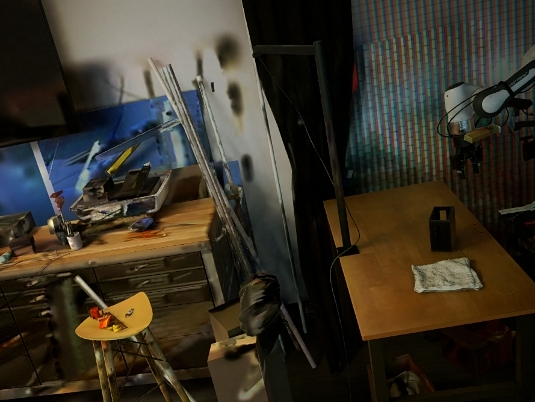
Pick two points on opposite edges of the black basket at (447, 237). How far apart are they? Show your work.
Physical size ≈ 18.8 cm
Edge pixels: (441, 206), (444, 251)
Apparent size = √((444 - 441)² + (251 - 206)²) = 45 px
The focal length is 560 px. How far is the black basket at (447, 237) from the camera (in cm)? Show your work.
Distance = focal length · physical size / apparent size = 560 · 18.8 / 45 = 234.0 cm
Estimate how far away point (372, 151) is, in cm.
303.9
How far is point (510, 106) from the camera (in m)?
2.47
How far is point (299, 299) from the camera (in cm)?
329.8
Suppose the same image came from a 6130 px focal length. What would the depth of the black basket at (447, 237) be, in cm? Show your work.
Distance = focal length · physical size / apparent size = 6130 · 18.8 / 45 = 2561.0 cm
